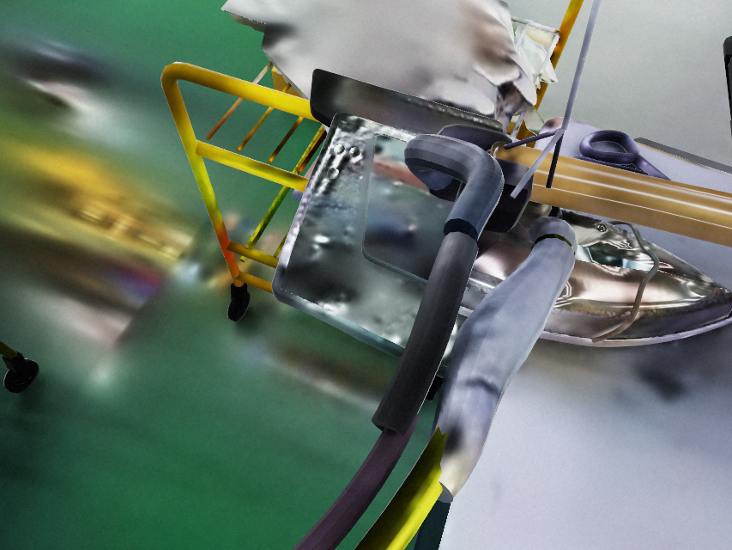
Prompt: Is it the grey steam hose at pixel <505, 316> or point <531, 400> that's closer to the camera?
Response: the grey steam hose at pixel <505, 316>

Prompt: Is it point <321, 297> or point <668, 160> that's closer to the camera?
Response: point <321, 297>

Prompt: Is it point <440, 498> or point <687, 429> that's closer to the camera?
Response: point <440, 498>

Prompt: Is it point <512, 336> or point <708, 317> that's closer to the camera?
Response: point <512, 336>

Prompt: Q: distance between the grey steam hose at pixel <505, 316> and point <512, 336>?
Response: 1.0 centimeters

